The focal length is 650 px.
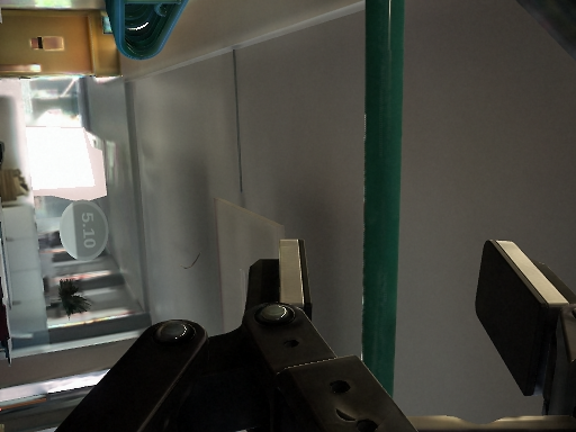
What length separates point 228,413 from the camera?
4.59 inches

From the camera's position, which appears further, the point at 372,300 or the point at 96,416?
the point at 372,300

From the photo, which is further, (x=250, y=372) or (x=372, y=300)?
(x=372, y=300)

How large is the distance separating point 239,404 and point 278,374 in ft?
0.068

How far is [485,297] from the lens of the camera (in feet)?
0.531

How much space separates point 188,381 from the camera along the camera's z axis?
10.6cm

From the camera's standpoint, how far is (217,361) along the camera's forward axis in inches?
4.54

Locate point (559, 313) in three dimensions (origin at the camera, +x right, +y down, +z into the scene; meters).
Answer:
(0.053, 0.019, 0.125)

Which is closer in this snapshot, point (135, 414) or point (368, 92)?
point (135, 414)

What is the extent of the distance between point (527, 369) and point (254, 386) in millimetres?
60

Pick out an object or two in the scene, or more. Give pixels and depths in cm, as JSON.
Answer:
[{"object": "green hanger", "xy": [388, 89], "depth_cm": 14.4}]

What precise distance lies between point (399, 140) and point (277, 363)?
6.7cm

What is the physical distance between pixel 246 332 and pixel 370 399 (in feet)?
0.108

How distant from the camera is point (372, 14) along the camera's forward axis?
0.141 metres

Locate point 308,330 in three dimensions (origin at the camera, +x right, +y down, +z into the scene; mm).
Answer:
(4, 20, 115)

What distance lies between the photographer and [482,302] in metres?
0.164

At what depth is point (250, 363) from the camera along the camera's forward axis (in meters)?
0.115

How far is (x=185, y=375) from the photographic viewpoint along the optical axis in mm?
104
